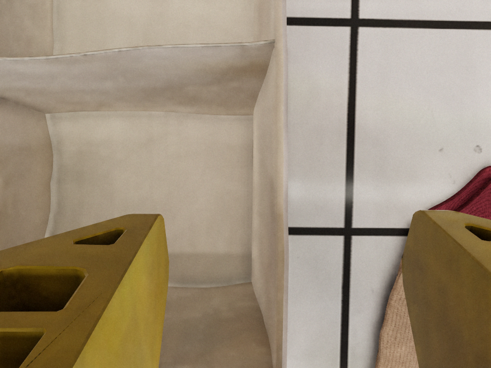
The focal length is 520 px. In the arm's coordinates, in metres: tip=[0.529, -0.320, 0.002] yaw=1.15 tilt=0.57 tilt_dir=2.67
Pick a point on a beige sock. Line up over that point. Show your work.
Beige sock: pixel (463, 192)
Where the gripper would land: (278, 226)
Error right in the picture ≈ 0.104 m
Error up in the picture ≈ -0.009 m, after correcting for the viewing angle (in raw pixels, the point is above the landing spot)
Picture right, in the arm's axes = (cos(yaw), sin(yaw)) = (cos(1.15), sin(1.15)) = (0.408, 0.913)
Picture up, in the arm's axes = (-sin(yaw), cos(yaw)) = (-0.913, 0.408)
Move = error right × picture right + error up × picture up = 0.104 × (0.408, 0.913) + (-0.009) × (-0.913, 0.408) = (0.051, 0.091) m
Goal = tip + move = (0.529, -0.320) + (0.051, 0.091) = (0.580, -0.229) m
Distance to move = √(0.051² + 0.091²) = 0.104 m
Already lined up (within 0.02 m)? 0.104 ≥ 0.02, so no
